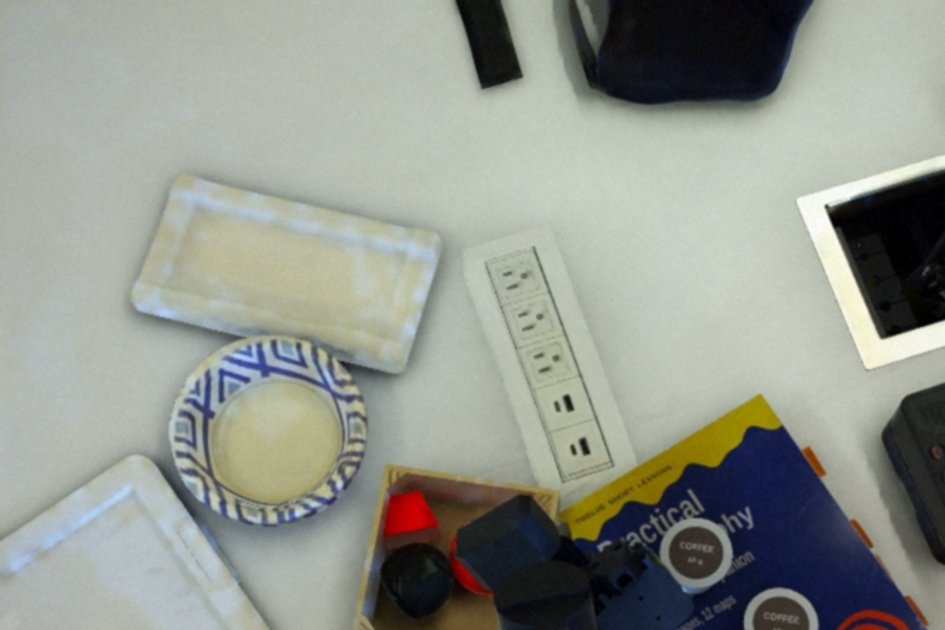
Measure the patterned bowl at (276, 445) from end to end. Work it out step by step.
Real span: about 15.1 cm
Edge pixels: (169, 430), (367, 430)
Apparent span = 367 - 169 = 198 px
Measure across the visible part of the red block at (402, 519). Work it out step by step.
Real span: about 3.6 cm
Edge pixels: (385, 523), (432, 514)
Apparent span = sqrt((432 - 385)^2 + (523 - 514)^2) = 48 px
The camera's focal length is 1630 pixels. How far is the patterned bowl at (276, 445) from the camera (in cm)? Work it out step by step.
Distance from the camera = focal length * real span / apparent span = 1630 * 15.1 / 198 = 124.3 cm
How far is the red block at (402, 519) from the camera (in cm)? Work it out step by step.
Distance from the camera = focal length * real span / apparent span = 1630 * 3.6 / 48 = 122.2 cm
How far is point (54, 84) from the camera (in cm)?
139.7
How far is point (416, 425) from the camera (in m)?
1.288
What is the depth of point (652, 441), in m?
1.281
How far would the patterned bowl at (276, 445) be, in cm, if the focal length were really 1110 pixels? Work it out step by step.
Distance from the camera = focal length * real span / apparent span = 1110 * 15.1 / 198 = 84.7 cm
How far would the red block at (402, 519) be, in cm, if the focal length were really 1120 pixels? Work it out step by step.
Distance from the camera = focal length * real span / apparent span = 1120 * 3.6 / 48 = 84.0 cm
